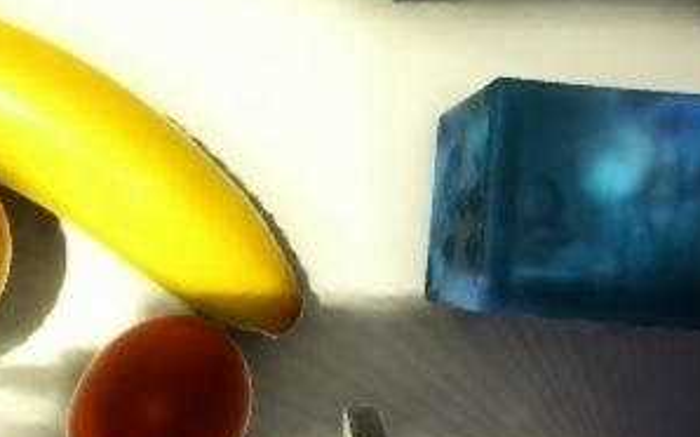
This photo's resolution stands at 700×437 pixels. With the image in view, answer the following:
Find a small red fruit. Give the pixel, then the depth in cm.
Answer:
[167, 424], 18.2 cm

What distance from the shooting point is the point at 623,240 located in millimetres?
190

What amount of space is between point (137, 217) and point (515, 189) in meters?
0.088

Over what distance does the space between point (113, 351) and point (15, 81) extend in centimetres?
7.0

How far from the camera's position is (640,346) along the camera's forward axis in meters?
0.244

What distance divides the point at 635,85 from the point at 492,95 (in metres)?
0.081

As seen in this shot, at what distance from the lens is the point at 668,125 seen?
0.194m

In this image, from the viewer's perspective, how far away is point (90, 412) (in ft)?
0.621

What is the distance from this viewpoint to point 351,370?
0.231 metres

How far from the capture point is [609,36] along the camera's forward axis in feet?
0.822

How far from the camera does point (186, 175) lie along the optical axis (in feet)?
0.646

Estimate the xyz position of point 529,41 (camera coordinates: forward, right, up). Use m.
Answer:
(0.247, 0.051, 0.051)

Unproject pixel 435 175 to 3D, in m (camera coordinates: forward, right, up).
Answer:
(0.236, 0.023, 0.012)

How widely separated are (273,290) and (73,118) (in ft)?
0.210

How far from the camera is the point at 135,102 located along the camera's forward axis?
0.201m

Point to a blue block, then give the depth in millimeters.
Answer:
[534,160], 189 millimeters
